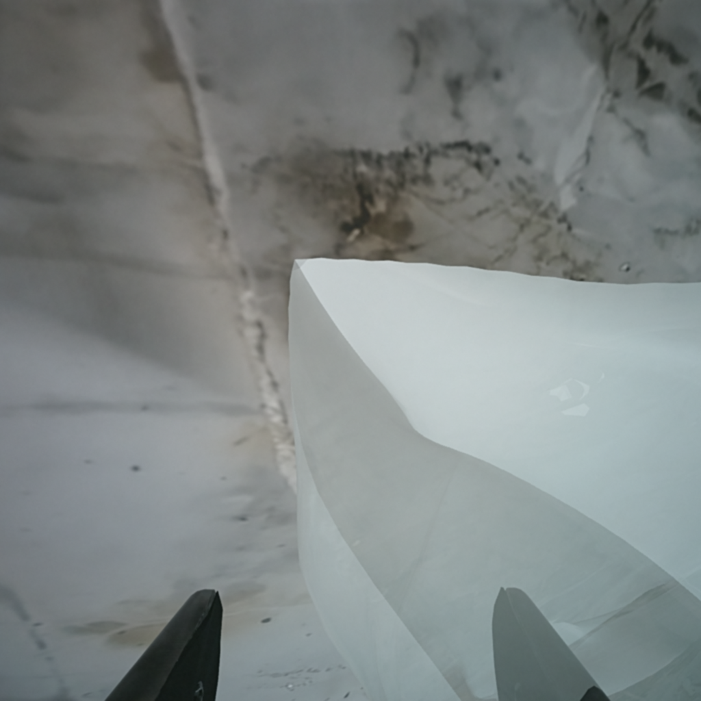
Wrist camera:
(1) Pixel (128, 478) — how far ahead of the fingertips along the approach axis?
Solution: 4.1 cm
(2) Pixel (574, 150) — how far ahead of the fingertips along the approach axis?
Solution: 7.9 cm
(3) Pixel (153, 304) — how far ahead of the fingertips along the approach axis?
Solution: 4.3 cm
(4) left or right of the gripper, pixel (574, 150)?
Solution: right
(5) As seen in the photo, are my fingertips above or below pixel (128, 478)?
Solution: below
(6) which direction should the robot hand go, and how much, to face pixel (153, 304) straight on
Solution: left: 4.6 cm; up: 4.6 cm
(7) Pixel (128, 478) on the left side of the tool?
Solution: yes
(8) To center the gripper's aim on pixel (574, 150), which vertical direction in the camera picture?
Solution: up
